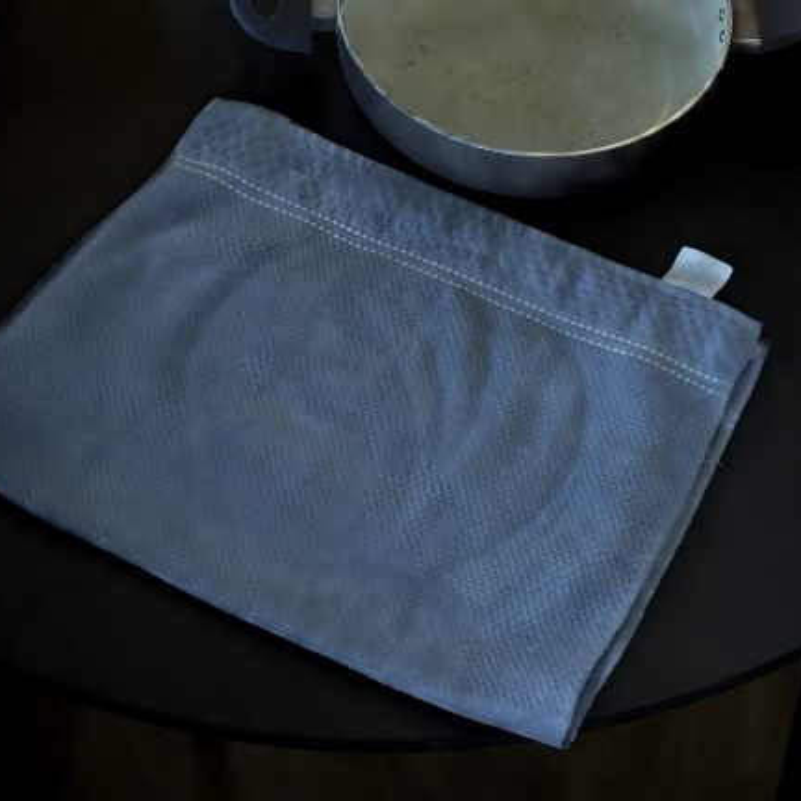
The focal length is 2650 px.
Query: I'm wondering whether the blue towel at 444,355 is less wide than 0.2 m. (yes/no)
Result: no
